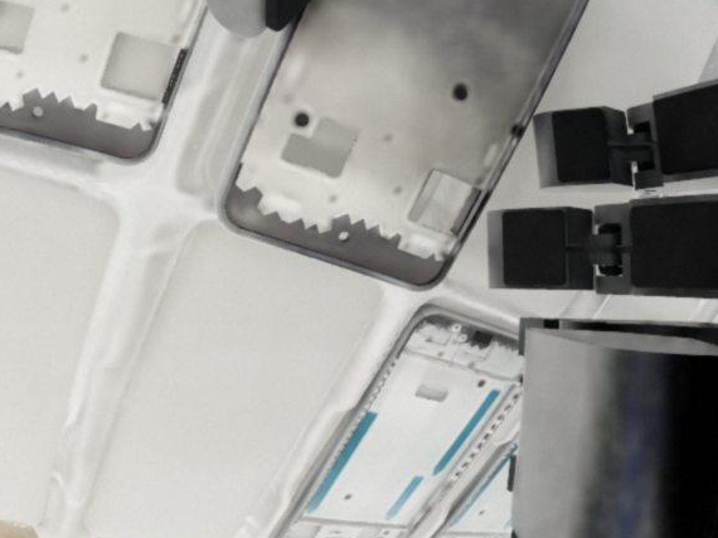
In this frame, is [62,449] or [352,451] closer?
[62,449]

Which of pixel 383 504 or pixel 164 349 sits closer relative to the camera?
pixel 164 349

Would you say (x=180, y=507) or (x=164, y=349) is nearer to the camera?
(x=164, y=349)

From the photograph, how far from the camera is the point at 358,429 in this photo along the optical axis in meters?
0.23

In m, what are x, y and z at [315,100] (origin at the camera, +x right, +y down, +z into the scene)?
(-0.010, -0.044, 0.141)

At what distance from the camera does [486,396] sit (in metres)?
0.25

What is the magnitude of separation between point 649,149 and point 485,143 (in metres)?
0.05

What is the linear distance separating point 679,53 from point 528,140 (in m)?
0.09

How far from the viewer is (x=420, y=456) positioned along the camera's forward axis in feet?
0.84

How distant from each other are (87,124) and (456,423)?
0.20 metres

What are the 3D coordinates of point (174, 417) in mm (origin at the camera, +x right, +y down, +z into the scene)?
(-73, 58, 205)

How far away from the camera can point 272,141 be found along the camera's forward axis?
14.2 cm

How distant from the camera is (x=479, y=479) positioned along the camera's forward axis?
0.908 ft

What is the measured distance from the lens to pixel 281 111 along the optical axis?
140 mm

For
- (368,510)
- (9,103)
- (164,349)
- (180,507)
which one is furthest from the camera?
(368,510)

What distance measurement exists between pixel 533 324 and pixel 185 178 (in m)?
0.12

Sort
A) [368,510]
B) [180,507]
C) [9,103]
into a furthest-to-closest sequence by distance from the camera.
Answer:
[368,510] → [180,507] → [9,103]

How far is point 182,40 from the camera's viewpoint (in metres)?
0.14

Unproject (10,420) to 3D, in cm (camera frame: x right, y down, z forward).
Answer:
(-13.6, 5.7, 18.1)

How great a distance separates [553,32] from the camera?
0.15 meters

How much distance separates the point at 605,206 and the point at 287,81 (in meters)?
0.09

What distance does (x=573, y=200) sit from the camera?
0.21m

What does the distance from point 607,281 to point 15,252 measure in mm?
180
